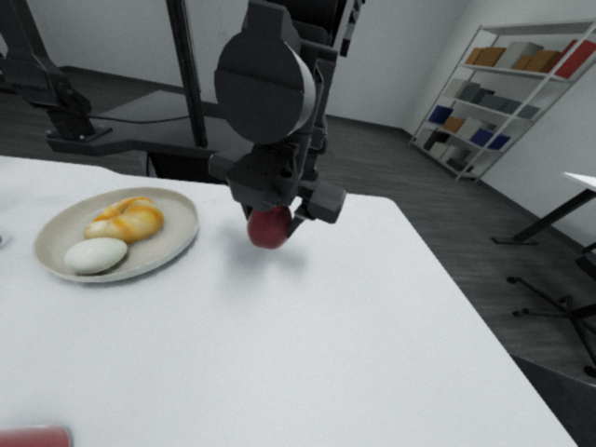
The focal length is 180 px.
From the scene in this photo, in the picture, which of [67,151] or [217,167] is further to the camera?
[67,151]

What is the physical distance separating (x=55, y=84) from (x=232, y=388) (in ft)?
2.242

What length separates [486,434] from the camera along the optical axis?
22.2 centimetres

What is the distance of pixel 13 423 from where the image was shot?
0.166 meters

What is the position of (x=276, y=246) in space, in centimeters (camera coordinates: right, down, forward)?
(-3.5, 3.6, 28.5)

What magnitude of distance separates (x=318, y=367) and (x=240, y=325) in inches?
4.66

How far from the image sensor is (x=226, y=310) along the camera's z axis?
10.49 inches

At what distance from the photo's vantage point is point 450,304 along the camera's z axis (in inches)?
13.65

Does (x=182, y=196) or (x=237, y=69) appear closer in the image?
(x=237, y=69)

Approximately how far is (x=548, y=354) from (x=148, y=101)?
255.8 cm

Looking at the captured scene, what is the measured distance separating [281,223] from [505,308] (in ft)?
6.320

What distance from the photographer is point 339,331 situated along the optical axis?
0.275m

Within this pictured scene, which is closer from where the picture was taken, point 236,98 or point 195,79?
point 236,98

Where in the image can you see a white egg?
[86, 260]

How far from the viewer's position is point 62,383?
7.43 inches

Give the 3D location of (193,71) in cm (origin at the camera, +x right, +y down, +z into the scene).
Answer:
(-25.3, -36.8, 43.5)

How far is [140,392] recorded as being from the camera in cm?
19.4

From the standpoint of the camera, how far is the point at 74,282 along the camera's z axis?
25.6 centimetres
